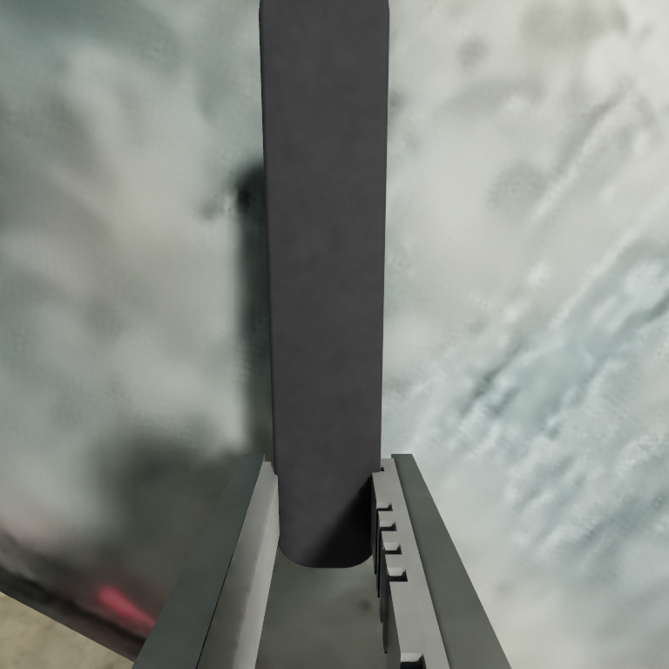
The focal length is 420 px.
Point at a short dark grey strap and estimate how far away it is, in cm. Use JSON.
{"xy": [309, 38], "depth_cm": 5.4}
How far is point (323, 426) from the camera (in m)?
0.07
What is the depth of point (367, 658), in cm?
12.7
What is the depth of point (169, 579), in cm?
12.2
